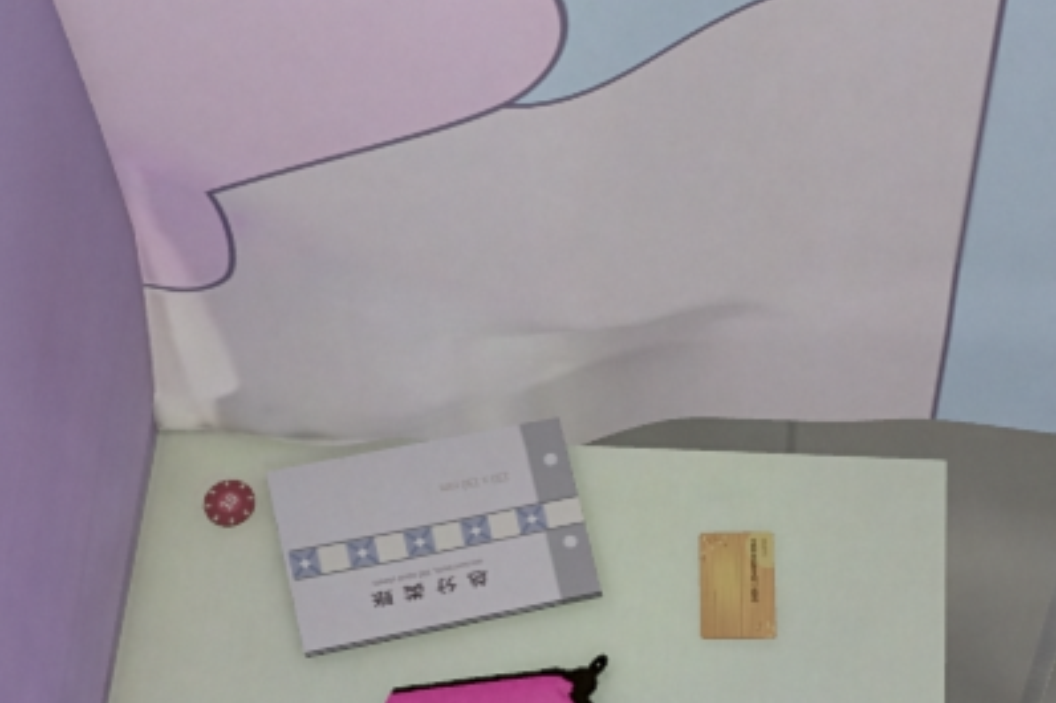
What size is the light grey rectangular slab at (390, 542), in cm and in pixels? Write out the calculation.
True span ≈ 22.3 cm
Endpoints: (286, 564), (580, 504)
Span in pixels = sqrt((580 - 286)^2 + (564 - 504)^2) = 300 px
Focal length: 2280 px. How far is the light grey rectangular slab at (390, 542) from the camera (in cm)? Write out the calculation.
Depth = focal length * true span / span in pixels = 2280 * 22.3 / 300 = 169.5 cm
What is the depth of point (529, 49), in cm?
133.1
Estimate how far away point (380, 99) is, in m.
1.384
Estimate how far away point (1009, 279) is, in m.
1.673
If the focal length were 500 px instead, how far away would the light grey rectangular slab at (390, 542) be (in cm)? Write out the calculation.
Depth = focal length * true span / span in pixels = 500 * 22.3 / 300 = 37.2 cm
